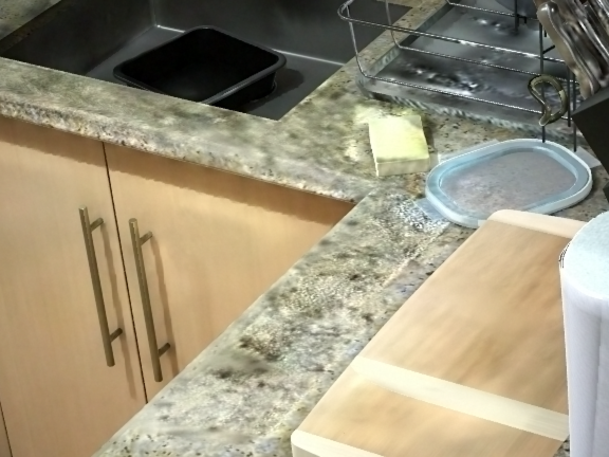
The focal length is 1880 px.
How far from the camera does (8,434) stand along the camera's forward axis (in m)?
2.998

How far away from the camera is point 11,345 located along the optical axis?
2.874 metres

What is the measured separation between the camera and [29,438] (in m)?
2.973

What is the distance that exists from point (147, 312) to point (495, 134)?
22.76 inches

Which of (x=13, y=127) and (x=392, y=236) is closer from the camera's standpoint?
(x=392, y=236)

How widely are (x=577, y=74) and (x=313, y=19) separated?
0.833 m

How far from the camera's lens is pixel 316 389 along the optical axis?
1919 mm

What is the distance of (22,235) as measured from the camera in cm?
272.4

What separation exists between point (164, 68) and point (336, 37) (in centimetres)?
26.4

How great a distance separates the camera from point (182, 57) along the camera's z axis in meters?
2.856

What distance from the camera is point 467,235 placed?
213.8cm

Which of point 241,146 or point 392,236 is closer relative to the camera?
point 392,236

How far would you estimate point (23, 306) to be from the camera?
2807mm

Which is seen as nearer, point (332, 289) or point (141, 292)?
point (332, 289)

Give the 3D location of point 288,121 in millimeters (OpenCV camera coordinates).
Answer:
(-21, -137, 2402)

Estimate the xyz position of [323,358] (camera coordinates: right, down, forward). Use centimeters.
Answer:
(1.9, 13.5, 196.5)

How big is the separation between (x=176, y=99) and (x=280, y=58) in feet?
1.051
